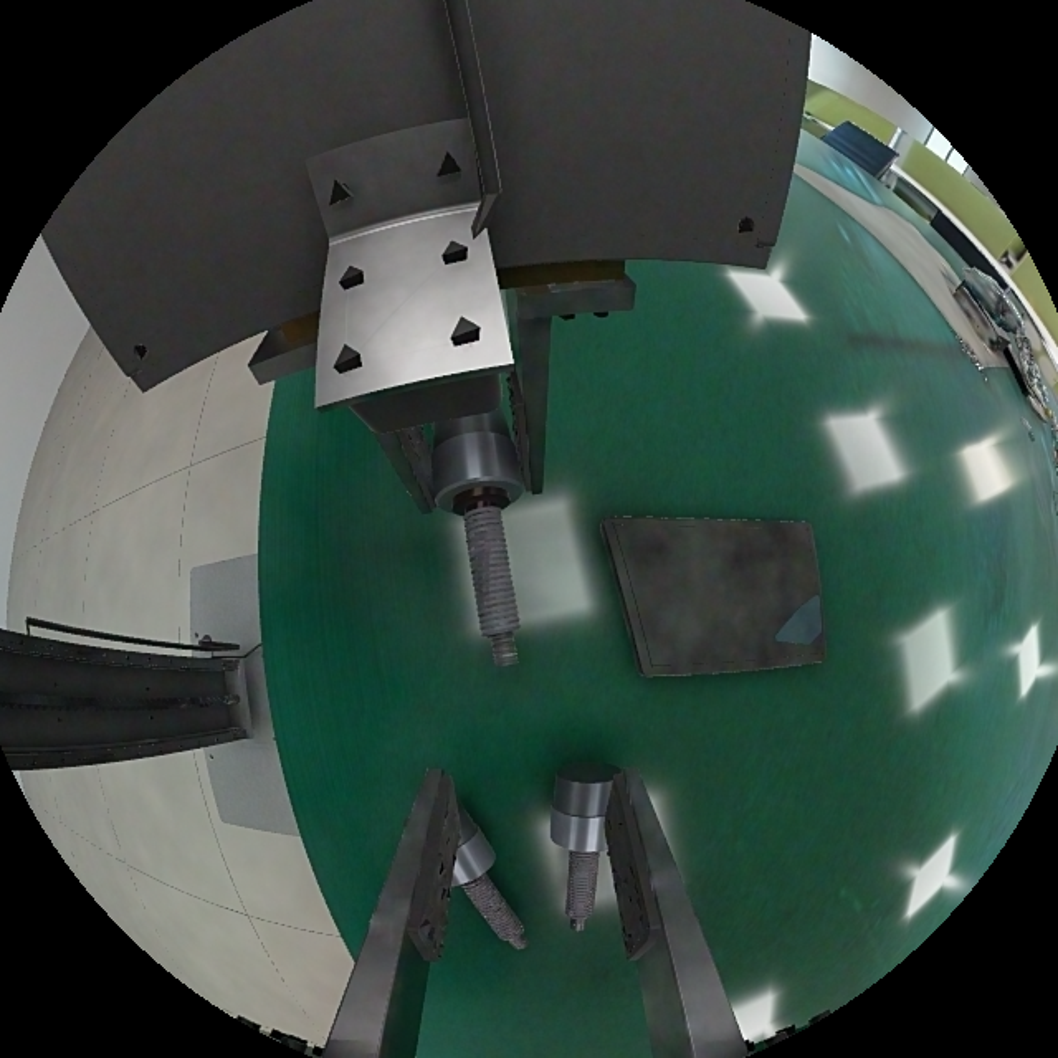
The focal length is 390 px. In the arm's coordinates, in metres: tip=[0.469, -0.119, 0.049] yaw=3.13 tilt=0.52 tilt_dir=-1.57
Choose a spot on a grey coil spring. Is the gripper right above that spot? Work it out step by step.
Grey coil spring: pixel (476, 523)
Where the gripper would land: (532, 737)
Gap right in the picture ≈ -0.019 m
Gap up in the picture ≈ 0.084 m
Picture right, in the arm's axes = (cos(yaw), sin(yaw)) = (cos(3.13), sin(3.13)) = (-1.000, 0.012)
Picture up, in the arm's axes = (-sin(yaw), cos(yaw)) = (-0.012, -1.000)
Move = gap right · picture right + gap up · picture up = -0.019 · (-1.000, 0.012) + 0.084 · (-0.012, -1.000) = (0.018, -0.084) m
Goal = tip + move = (0.469, -0.119) + (0.018, -0.084) = (0.487, -0.203) m
Distance to move = √(0.018² + (-0.084)²) = 0.086 m
Lined up (within 0.02 m)? 0.086 ≥ 0.02, so no
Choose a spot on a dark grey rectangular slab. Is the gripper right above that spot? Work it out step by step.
Dark grey rectangular slab: pixel (748, 577)
Where the gripper would land: (532, 737)
Gap right in the picture ≈ 0.108 m
Gap up in the picture ≈ 0.072 m
Picture right, in the arm's axes = (cos(yaw), sin(yaw)) = (cos(3.13), sin(3.13)) = (-1.000, 0.012)
Picture up, in the arm's axes = (-sin(yaw), cos(yaw)) = (-0.012, -1.000)
Move = gap right · picture right + gap up · picture up = 0.108 · (-1.000, 0.012) + 0.072 · (-0.012, -1.000) = (-0.109, -0.071) m
Goal = tip + move = (0.469, -0.119) + (-0.109, -0.071) = (0.360, -0.190) m
Distance to move = √((-0.109)² + (-0.071)²) = 0.130 m
Lined up (within 0.02 m)? 0.130 ≥ 0.02, so no
